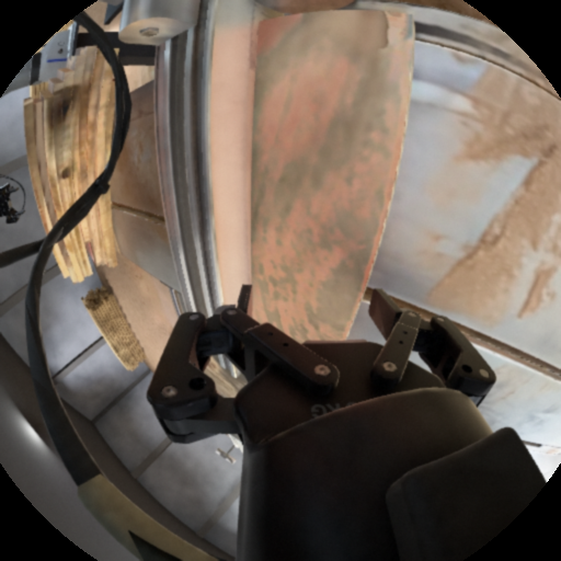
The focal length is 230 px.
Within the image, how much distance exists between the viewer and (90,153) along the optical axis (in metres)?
0.275

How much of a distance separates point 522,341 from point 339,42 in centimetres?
27.3

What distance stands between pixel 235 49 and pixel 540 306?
295mm

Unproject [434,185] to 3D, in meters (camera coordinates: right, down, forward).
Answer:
(0.105, -0.065, 0.124)

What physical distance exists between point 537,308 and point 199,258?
0.294 m

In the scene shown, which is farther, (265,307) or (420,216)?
(265,307)

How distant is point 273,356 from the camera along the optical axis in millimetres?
81

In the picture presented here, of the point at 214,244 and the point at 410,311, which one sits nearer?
the point at 410,311

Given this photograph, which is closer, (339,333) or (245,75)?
(245,75)

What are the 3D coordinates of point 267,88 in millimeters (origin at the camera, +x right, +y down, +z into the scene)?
(-8, -126, 114)

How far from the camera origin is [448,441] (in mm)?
26

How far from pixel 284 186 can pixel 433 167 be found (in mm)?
105

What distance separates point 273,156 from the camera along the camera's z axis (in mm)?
141

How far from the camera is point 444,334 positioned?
100 millimetres

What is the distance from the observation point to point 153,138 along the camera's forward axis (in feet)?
0.772

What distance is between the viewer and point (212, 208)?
0.459 ft

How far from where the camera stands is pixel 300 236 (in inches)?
6.43
